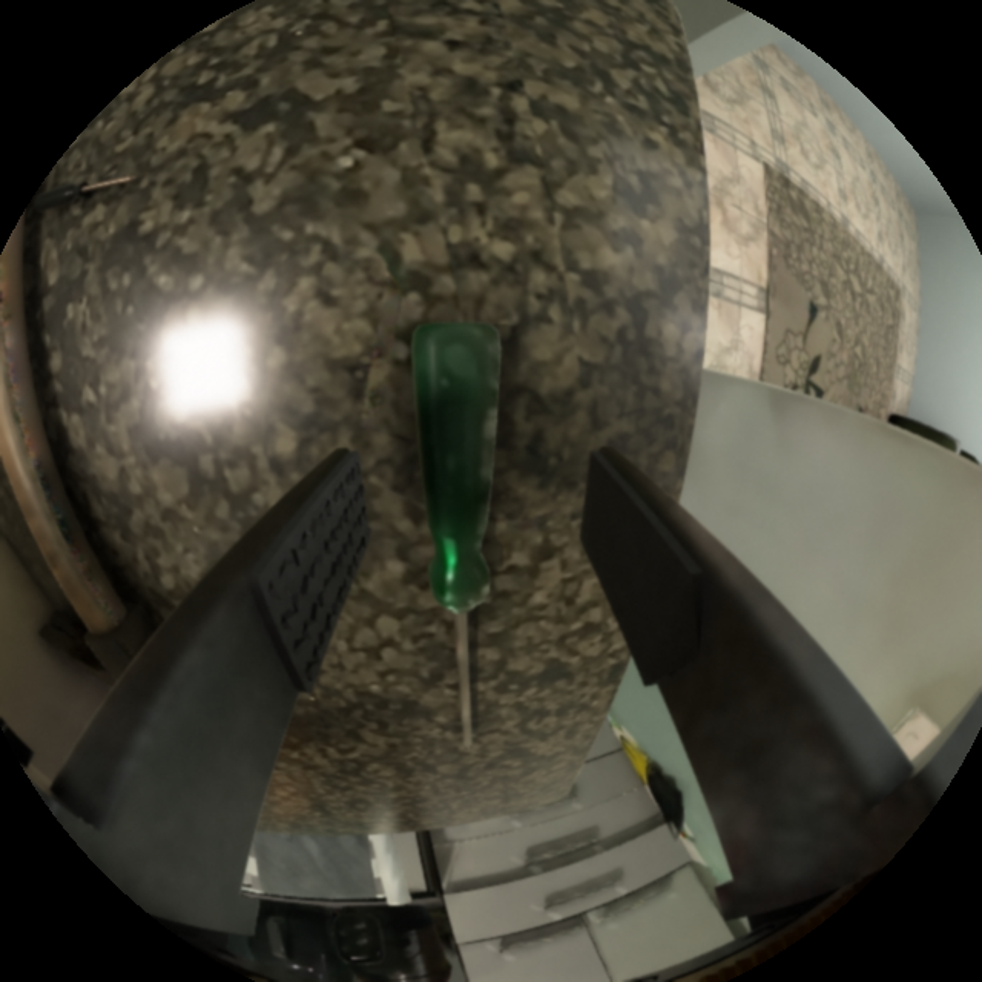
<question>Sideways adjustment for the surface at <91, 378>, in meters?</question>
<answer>Looks like 0.158 m left.</answer>
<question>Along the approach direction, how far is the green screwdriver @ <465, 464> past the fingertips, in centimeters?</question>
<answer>Around 2.7 cm to go.</answer>
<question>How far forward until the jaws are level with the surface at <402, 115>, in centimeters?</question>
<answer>4.9 cm more.</answer>
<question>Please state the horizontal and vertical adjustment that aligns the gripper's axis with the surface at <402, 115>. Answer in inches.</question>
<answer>Move 1.0 in left and 4.9 in up.</answer>
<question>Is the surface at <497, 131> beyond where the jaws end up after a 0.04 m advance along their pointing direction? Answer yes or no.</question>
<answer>yes</answer>
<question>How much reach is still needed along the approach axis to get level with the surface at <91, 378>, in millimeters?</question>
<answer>Estimated 21 mm.</answer>
